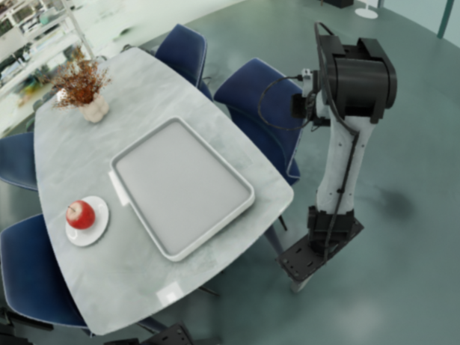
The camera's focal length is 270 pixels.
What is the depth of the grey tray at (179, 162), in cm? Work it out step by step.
Real size ≈ 26.9 cm
Opposite edges: (137, 216), (218, 153)
Size in pixels = √((218 − 137)² + (216 − 153)²) = 103 px
Distance = focal length × real size / size in pixels = 270 × 26.9 / 103 = 70.5 cm
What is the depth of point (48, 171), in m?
0.83
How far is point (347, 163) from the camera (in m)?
0.36
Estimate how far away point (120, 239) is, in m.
0.64
